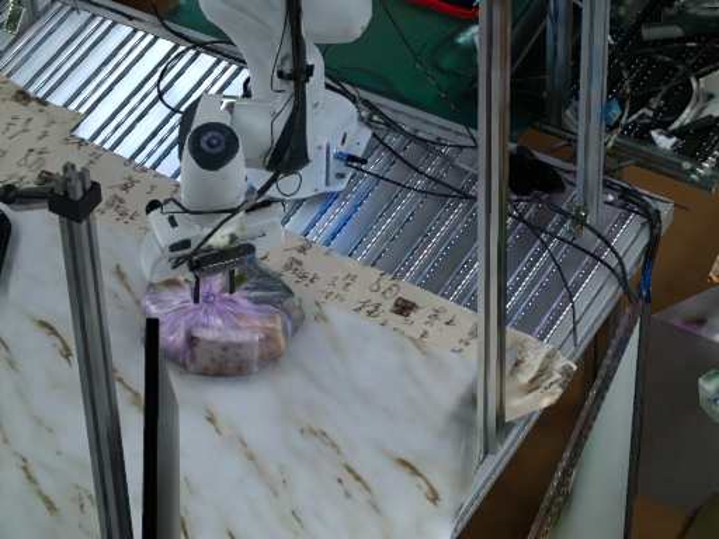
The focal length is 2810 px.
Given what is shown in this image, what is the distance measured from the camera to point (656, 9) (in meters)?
4.655

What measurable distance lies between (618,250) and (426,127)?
398 millimetres

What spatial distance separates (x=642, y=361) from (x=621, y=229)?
221mm

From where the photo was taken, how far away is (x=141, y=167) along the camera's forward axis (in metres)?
4.334

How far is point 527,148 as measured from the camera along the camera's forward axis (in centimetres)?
426.7

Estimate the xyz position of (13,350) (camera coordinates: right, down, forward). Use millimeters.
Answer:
(-501, 117, 4071)

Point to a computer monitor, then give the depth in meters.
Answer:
(157, 426), 3.270 meters

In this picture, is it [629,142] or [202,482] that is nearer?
[202,482]

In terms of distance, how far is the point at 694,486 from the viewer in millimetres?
4732

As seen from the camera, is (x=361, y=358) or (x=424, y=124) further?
(x=424, y=124)

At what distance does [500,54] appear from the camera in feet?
11.254

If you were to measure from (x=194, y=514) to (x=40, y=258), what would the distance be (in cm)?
56.1

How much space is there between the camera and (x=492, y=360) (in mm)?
3789

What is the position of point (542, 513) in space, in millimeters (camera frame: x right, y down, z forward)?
(254, 337, 3891)

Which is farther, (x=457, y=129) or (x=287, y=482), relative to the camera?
(x=457, y=129)

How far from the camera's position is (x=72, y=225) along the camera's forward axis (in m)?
3.111

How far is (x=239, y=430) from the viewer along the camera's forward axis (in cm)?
395.2

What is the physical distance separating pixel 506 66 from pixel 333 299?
2.497 ft
